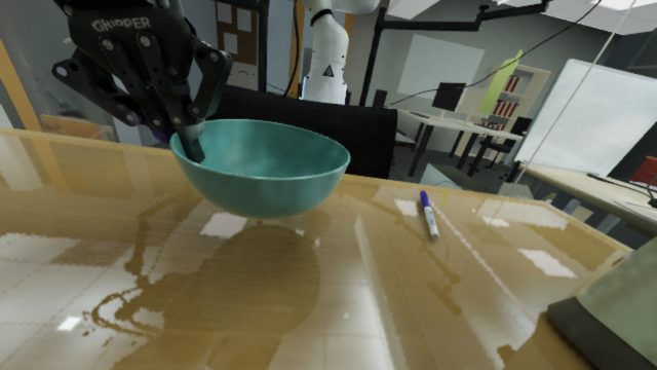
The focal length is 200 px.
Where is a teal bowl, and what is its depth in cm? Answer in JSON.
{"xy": [257, 185], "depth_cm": 14.6}
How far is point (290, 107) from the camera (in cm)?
48.6
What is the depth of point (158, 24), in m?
0.151
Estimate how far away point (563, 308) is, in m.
0.197
